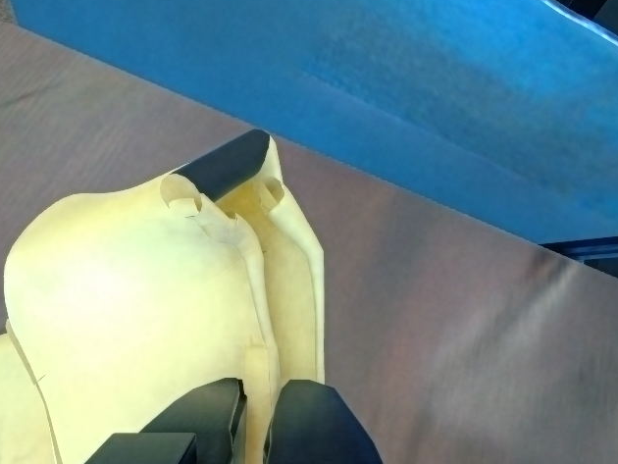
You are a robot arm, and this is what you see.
Query: The spot at (103, 64) is how far from the camera (millimetres)?
Result: 322
Query: the depth at the spot at (37, 314) (millimetres)?
Result: 143
Query: Quick one: depth of the spot at (115, 193) (millimetres)?
Result: 140
